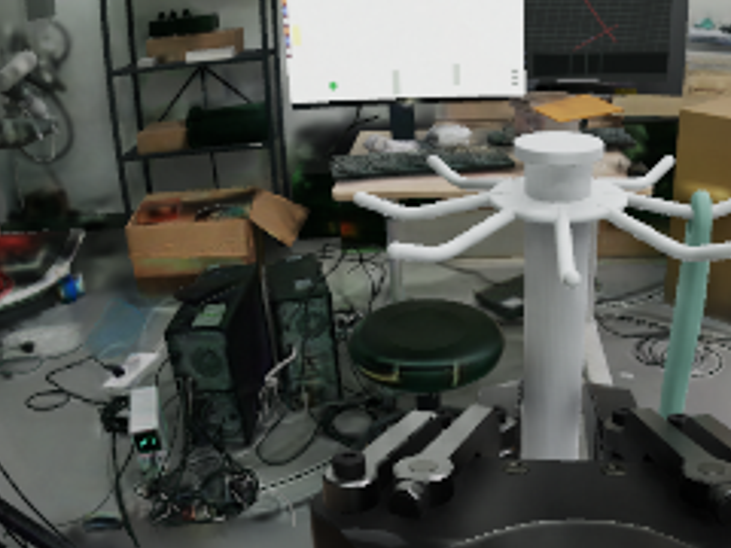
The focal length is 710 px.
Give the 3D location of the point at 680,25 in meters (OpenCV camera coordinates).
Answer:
(0.818, -0.678, 1.698)

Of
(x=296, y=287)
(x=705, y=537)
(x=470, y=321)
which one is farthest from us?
(x=296, y=287)

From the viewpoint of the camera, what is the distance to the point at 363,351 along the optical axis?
1.364m

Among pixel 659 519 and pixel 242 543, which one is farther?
pixel 242 543

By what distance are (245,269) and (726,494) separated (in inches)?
75.27

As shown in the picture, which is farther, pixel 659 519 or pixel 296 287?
pixel 296 287

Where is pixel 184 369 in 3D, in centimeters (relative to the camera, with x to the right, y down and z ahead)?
(-45.2, 23.0, 172.4)

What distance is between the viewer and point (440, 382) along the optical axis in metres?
1.283

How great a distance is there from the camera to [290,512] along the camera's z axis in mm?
1571

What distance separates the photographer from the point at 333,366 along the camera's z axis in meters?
1.917

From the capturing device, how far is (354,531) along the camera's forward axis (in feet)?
0.373

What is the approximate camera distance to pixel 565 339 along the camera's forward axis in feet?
0.661

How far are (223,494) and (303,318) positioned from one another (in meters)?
0.499

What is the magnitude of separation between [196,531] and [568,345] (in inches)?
59.58

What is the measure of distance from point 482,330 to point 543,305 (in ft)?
4.004

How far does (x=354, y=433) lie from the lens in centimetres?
182.9

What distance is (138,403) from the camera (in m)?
1.761
